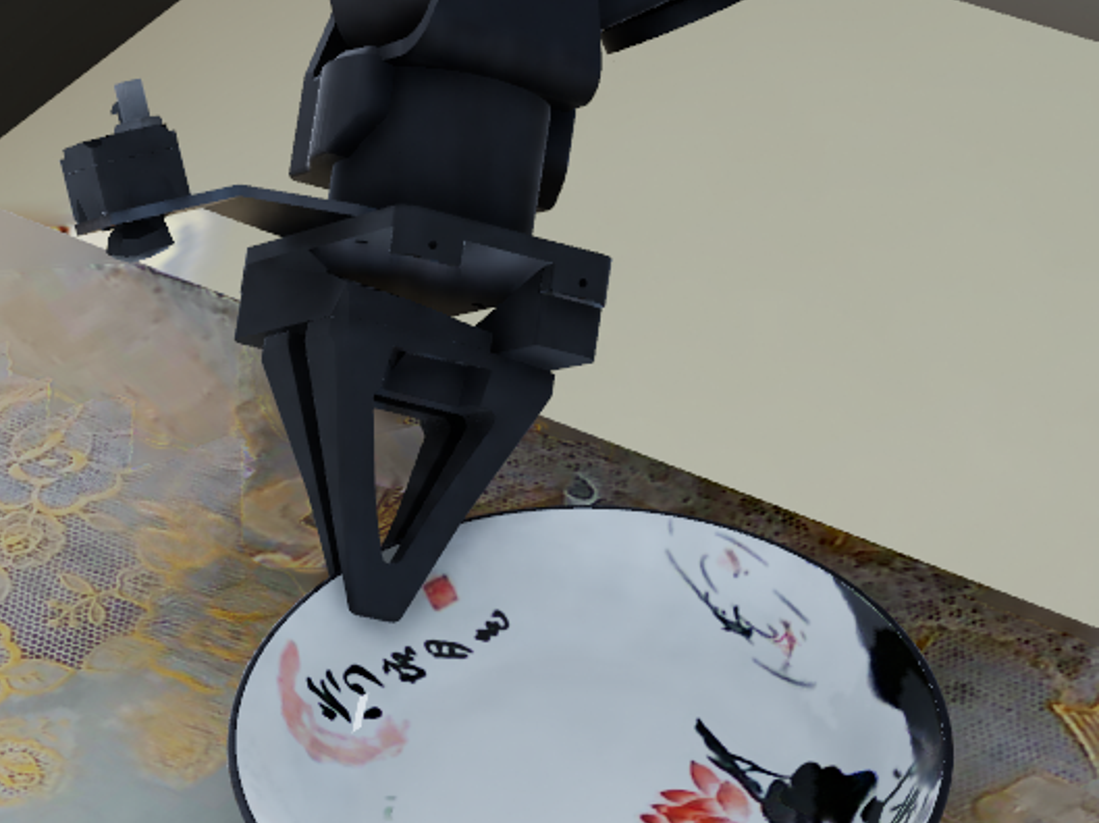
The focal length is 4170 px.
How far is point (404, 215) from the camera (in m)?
1.085
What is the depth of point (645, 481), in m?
1.227
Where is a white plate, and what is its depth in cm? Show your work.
Pixel: (765, 738)
Edges: (226, 756), (953, 756)
Size in the image = 953 - 226 = 727 px
Real size ≈ 18.3 cm
Depth = focal length · real size / size in the image = 4170 · 18.3 / 727 = 105.0 cm
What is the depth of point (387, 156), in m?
1.122
